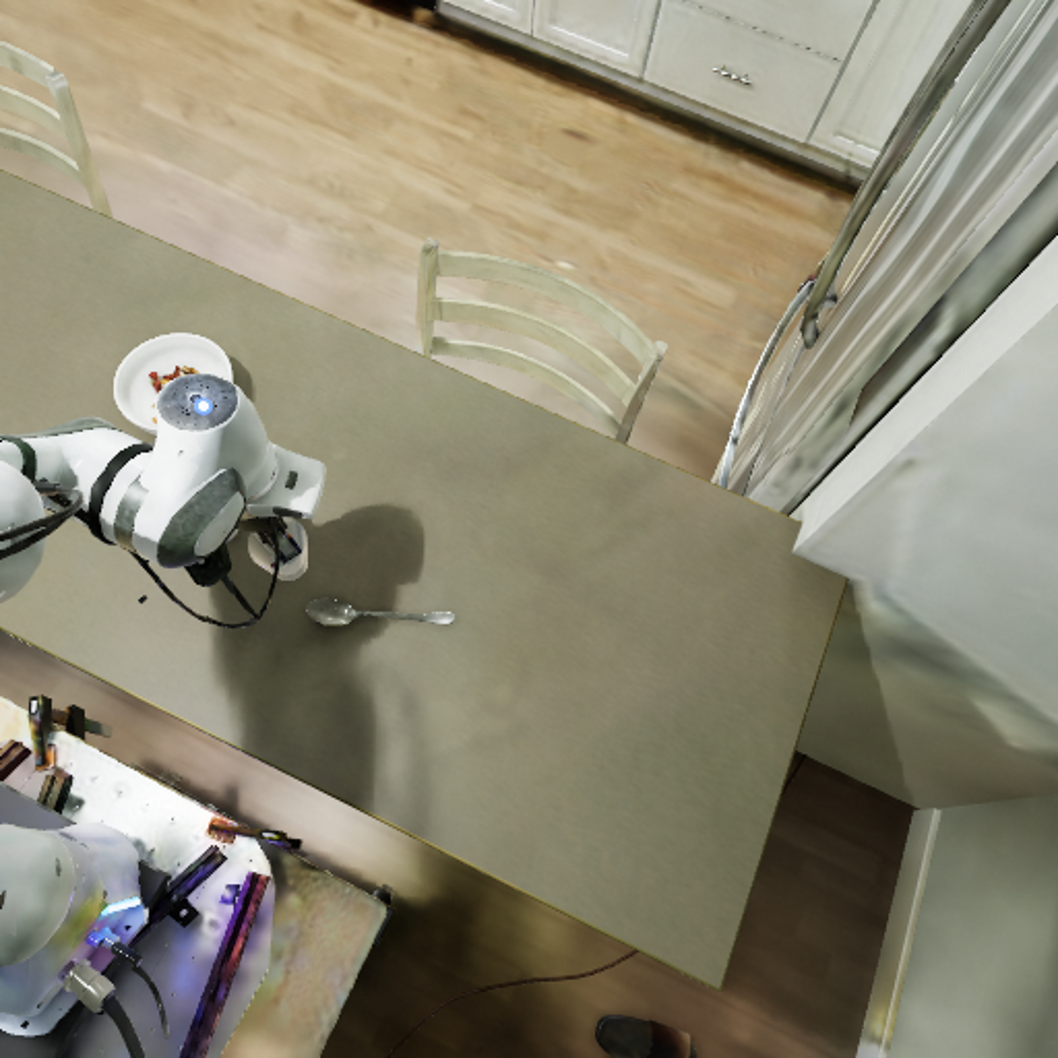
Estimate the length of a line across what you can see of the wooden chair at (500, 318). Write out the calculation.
Real size ≈ 43.7 cm
Edges: (417, 282), (650, 385)
Size in pixels = √((650 − 417)² + (385 − 282)²) = 255 px
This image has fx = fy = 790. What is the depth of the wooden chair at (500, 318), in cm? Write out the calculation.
Distance from the camera = focal length × real size / size in pixels = 790 × 43.7 / 255 = 135.4 cm
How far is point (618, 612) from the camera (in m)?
1.130
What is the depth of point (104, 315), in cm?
125.1
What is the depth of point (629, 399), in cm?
139.4
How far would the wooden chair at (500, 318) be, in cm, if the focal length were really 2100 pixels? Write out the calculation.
Distance from the camera = focal length × real size / size in pixels = 2100 × 43.7 / 255 = 359.9 cm
